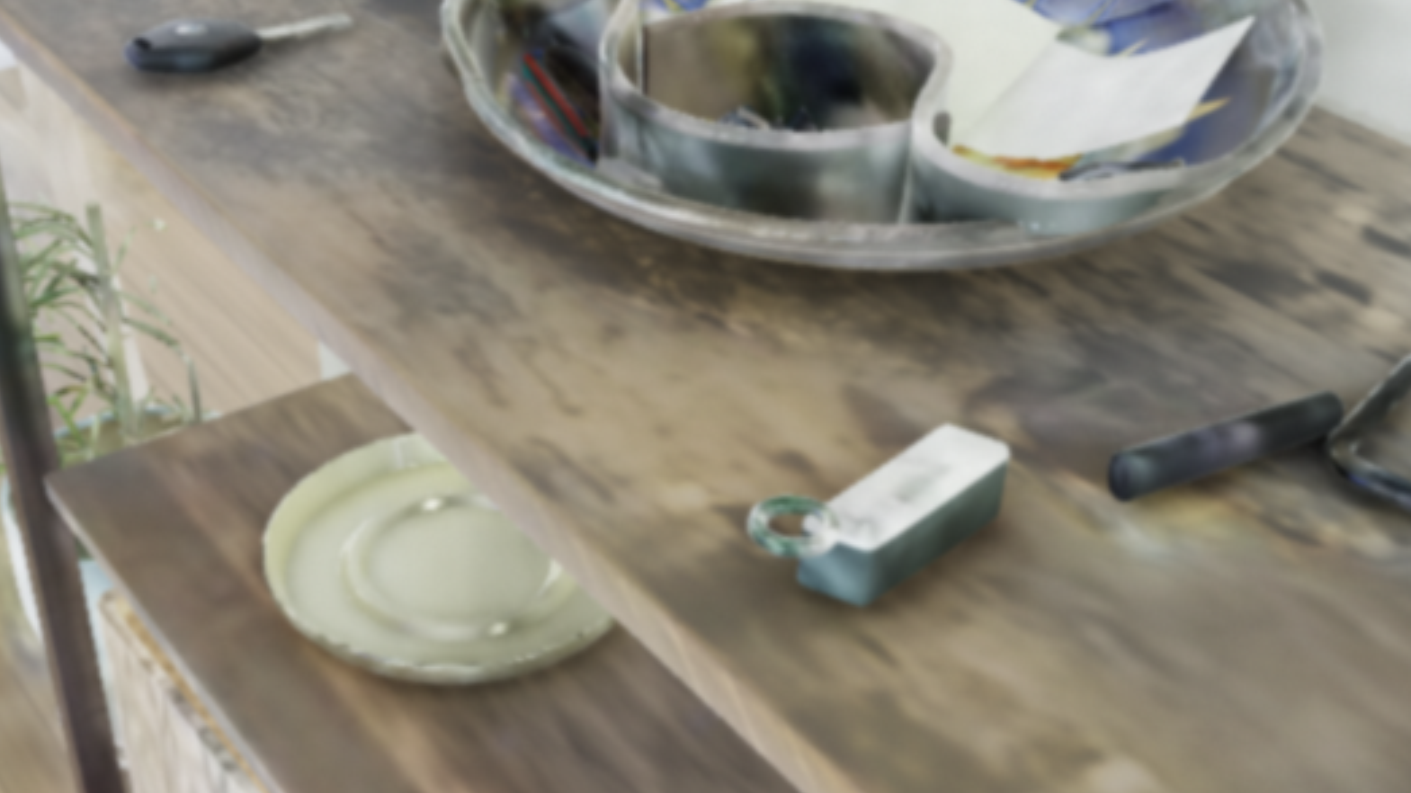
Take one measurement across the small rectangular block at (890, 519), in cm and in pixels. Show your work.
Actual size ≈ 2.5 cm
Opposite edges: (871, 473), (913, 573)
Apparent size = sqrt((913 - 871)^2 + (573 - 473)^2) = 108 px
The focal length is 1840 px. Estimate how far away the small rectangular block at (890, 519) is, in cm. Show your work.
Distance from the camera = focal length * actual size / apparent size = 1840 * 2.5 / 108 = 42.6 cm
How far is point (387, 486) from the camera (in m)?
1.026
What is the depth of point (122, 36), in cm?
70.0
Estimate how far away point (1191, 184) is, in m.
0.509
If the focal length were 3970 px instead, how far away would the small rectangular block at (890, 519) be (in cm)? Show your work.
Distance from the camera = focal length * actual size / apparent size = 3970 * 2.5 / 108 = 91.9 cm
